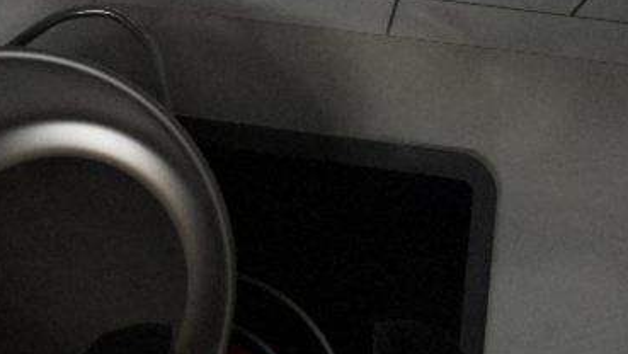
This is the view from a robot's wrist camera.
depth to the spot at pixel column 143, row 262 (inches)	10
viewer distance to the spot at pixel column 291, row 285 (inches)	10
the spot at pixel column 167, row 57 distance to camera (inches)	10
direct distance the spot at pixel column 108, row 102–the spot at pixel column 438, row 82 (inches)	4
